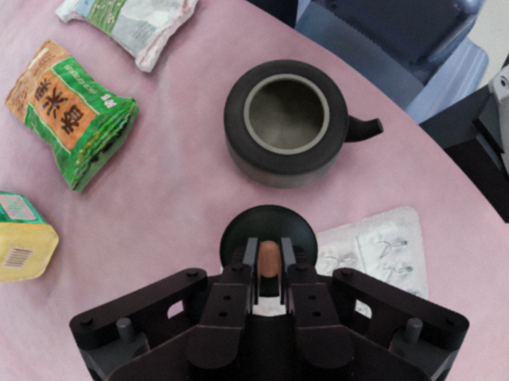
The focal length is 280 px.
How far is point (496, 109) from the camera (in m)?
0.22
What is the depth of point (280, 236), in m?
0.16
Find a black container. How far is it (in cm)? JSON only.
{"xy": [290, 142], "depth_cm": 23.4}
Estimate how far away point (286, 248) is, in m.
0.14
